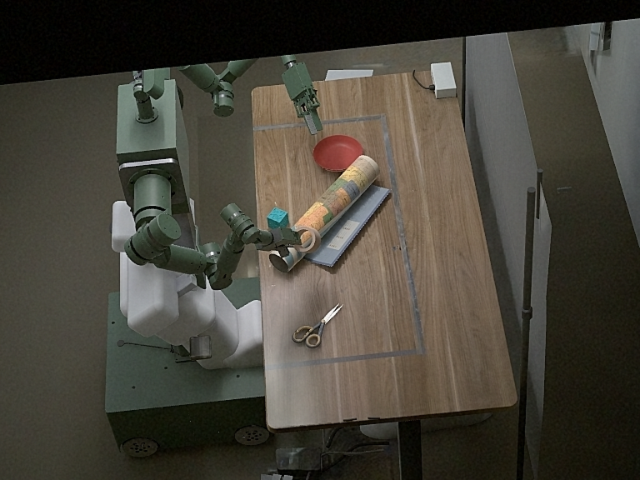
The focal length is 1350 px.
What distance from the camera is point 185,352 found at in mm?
4810

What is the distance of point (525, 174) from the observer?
151.26 inches

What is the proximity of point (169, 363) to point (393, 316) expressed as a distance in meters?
1.014

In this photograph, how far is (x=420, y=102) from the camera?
481.4cm

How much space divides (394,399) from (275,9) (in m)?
1.607

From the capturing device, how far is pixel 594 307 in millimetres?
5241

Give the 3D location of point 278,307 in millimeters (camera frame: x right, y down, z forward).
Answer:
(-130, 214, 4249)

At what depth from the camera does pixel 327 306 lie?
423.9cm

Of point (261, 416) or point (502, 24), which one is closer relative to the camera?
point (502, 24)

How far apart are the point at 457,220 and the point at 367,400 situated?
760mm

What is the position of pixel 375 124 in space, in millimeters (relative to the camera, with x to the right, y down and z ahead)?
(195, -406, 4756)

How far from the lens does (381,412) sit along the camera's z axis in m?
3.963

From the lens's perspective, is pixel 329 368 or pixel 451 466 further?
pixel 451 466

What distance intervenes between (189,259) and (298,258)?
1.535ft

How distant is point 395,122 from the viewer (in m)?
4.754

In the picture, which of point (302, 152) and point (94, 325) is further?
point (94, 325)

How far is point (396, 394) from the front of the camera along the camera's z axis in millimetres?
4001
